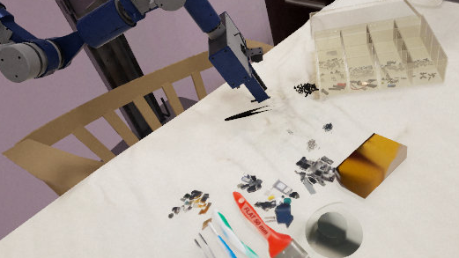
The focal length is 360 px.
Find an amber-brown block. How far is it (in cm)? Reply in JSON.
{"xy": [360, 170], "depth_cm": 55.8}
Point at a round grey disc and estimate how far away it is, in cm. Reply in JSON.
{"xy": [341, 239], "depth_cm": 50.2}
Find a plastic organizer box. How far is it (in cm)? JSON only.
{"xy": [410, 51], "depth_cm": 70.2}
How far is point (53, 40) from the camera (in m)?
0.666
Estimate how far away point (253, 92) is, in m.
0.763
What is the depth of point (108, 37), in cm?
63.7
